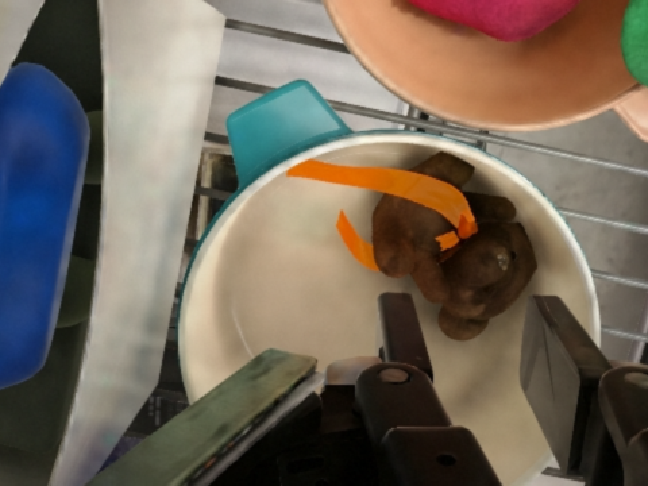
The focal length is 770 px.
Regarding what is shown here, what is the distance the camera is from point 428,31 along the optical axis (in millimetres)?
263

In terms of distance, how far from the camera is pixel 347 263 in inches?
10.99

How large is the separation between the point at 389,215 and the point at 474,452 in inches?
6.47

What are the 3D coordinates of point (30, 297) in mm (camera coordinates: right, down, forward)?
(-55, 10, 143)

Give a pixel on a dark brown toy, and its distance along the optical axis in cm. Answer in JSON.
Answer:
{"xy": [432, 211], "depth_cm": 25.6}

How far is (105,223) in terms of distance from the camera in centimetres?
14.0

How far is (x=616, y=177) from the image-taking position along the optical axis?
1012 mm

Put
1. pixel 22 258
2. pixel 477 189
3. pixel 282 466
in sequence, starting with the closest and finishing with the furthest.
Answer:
pixel 282 466, pixel 22 258, pixel 477 189

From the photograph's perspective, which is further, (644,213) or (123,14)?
(644,213)

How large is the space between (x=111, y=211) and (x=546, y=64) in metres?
0.171

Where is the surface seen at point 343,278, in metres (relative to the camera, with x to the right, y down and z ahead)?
(0.007, 0.013, 0.280)

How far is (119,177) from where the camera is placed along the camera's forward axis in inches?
5.78

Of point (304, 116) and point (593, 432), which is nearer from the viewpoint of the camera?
point (593, 432)

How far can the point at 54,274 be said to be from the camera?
0.145 metres

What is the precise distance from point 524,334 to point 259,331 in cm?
13.5

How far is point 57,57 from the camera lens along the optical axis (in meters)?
0.188

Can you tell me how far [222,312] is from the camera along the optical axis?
0.913 ft

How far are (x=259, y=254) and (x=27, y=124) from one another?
0.150 metres
